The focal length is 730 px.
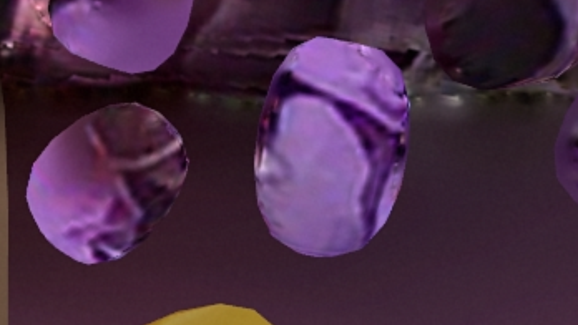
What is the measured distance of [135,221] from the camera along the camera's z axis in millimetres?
164

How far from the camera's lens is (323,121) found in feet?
0.52

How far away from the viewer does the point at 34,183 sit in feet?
0.53

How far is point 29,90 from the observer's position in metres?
0.19

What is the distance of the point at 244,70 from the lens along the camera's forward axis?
190 millimetres

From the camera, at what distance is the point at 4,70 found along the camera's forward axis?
18.8cm

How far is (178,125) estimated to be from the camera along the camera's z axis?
0.620 feet

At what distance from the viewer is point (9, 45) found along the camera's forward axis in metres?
0.19
